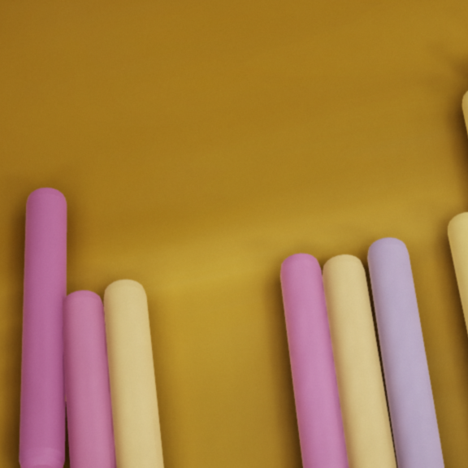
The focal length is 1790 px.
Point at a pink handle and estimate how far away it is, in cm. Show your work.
Position in the image: (45, 241)
Endpoints: (22, 327), (63, 328)
Size in the image = sqrt((63 - 22)^2 + (328 - 327)^2) = 41 px
Physical size: about 1.2 cm
Distance = focal length * physical size / size in the image = 1790 * 1.2 / 41 = 52.4 cm
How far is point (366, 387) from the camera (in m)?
0.520
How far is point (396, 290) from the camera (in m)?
0.542
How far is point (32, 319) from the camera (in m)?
0.536
